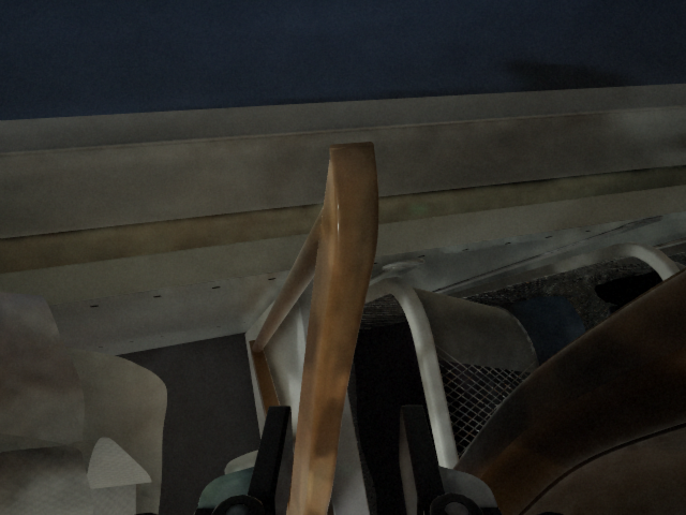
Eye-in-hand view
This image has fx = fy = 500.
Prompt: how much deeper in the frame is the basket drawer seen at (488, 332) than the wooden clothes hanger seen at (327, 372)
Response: 5.7in

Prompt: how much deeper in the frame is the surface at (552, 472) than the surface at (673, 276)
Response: 1.7in

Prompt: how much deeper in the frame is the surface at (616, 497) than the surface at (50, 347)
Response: 2.0in

